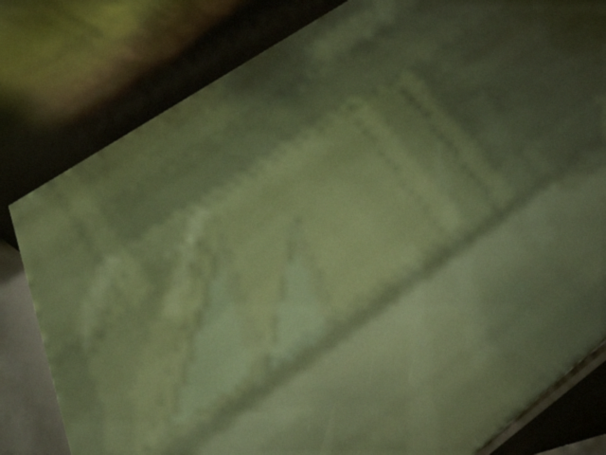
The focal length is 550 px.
(1) which of the point at <8, 10> and the point at <389, 342> does the camera see from farther away
Solution: As for the point at <8, 10> and the point at <389, 342>, the farther away is the point at <8, 10>.
(2) Say how much deeper the point at <429, 64> sits than the point at <416, 440>.
Solution: The additional distance from the camera to the point at <429, 64>, beyond the point at <416, 440>, is 9.4 centimetres.
(3) how far the point at <143, 312> from the point at <389, 342>
Solution: As the crow flies, the point at <143, 312> to the point at <389, 342> is 9.3 centimetres.
(4) Depth reading at the point at <143, 312>?
Solution: As far as I can tell, the point at <143, 312> is 20.4 centimetres from the camera.
(5) The point at <518, 102> is how far from the camera?
Solution: The point at <518, 102> appears at a camera distance of 21.5 centimetres.
(6) What depth does the camera see the point at <522, 190> at?
Solution: The depth at the point at <522, 190> is 18.9 centimetres.
(7) In the actual world, the point at <522, 190> is how far from the point at <518, 102>?
Solution: From the point at <522, 190> to the point at <518, 102> it is 4.5 centimetres.
